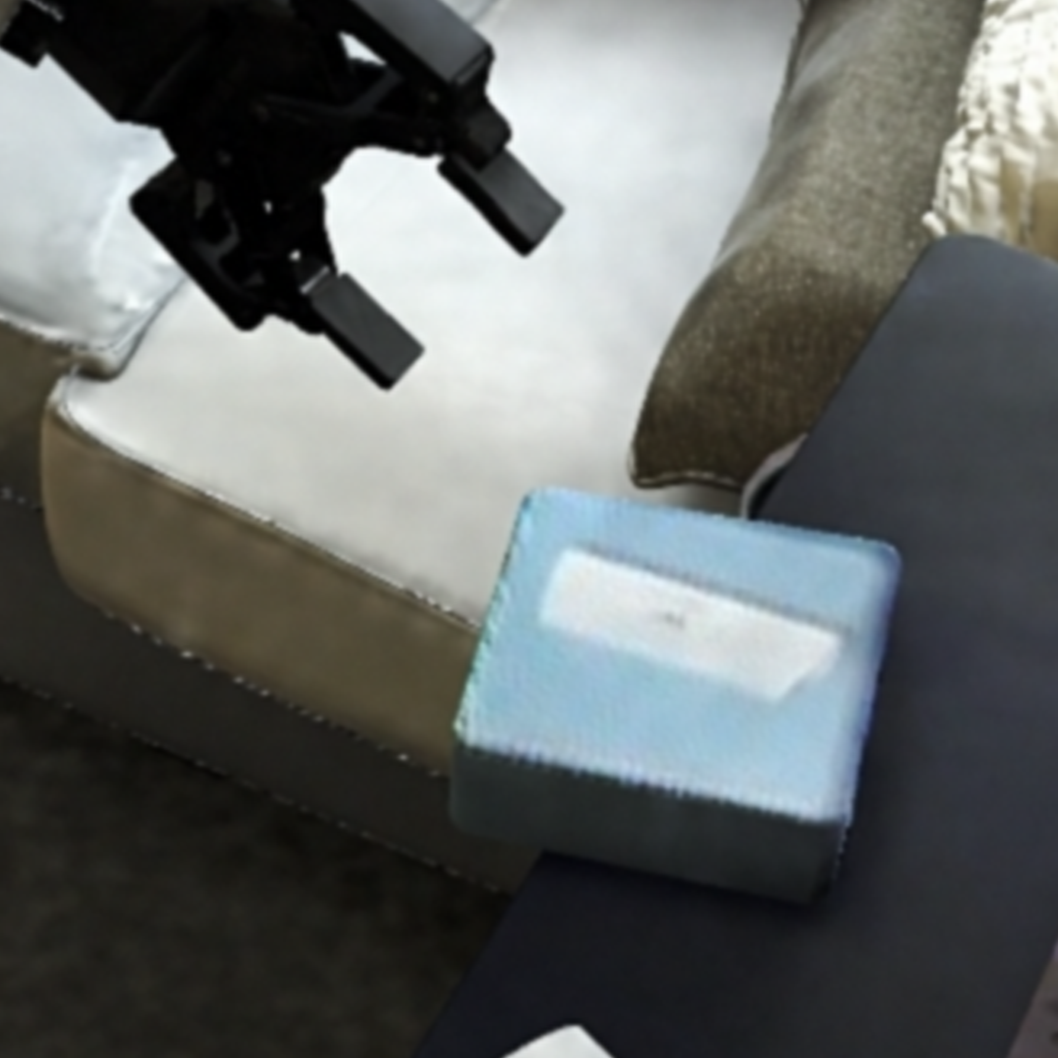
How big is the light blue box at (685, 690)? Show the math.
Real size ≈ 12.0 cm
Opposite edges: (479, 648), (868, 728)
Size in pixels = √((868 - 479)² + (728 - 648)²) = 397 px
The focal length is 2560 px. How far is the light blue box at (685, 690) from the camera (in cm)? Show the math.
Depth = focal length · real size / size in pixels = 2560 · 12.0 / 397 = 77.4 cm
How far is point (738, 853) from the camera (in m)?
0.762
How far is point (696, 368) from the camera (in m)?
1.222
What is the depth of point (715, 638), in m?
0.786
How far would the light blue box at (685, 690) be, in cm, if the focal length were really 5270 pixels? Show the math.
Depth = focal length · real size / size in pixels = 5270 · 12.0 / 397 = 159.3 cm
